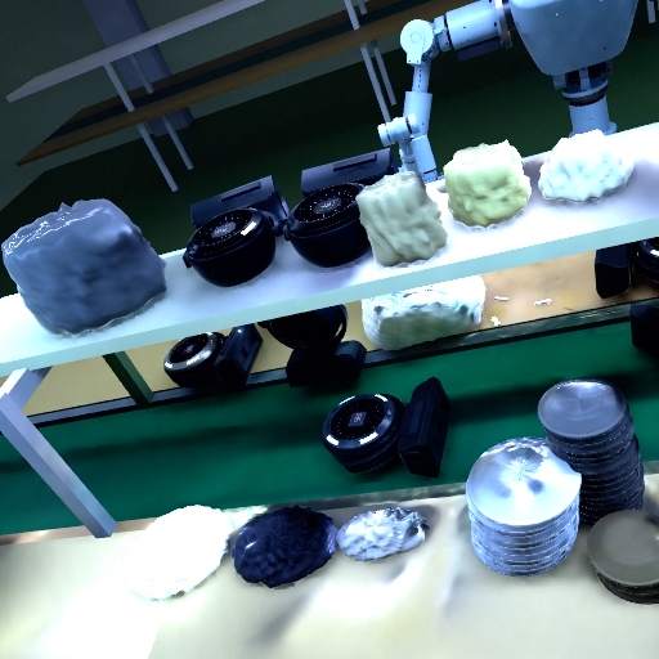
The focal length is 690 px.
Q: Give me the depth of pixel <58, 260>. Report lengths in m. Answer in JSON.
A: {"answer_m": 1.37}
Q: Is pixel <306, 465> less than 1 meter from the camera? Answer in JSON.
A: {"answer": false}
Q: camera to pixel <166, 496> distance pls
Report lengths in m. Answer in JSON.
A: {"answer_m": 1.70}
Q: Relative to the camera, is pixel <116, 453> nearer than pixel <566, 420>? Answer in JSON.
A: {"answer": false}
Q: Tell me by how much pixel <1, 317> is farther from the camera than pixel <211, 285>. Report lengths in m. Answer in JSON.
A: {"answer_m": 0.30}
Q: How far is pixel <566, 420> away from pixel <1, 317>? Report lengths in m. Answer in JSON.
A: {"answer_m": 1.38}
